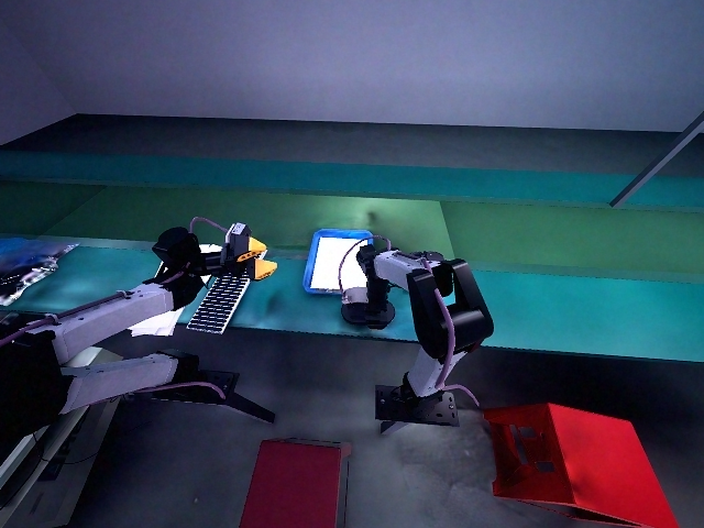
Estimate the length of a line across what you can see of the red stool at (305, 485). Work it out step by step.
Actual size ≈ 27.6 cm
Endpoints: (251, 480), (338, 489)
Apparent size = √((338 - 251)² + (489 - 480)²) = 87 px
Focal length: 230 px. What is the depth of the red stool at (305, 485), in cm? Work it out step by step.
Depth = focal length × actual size / apparent size = 230 × 27.6 / 87 = 73.0 cm
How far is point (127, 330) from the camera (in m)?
1.52
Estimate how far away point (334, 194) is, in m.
1.23
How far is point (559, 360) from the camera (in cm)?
140.6
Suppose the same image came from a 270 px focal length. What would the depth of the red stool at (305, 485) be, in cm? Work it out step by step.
Depth = focal length × actual size / apparent size = 270 × 27.6 / 87 = 85.7 cm
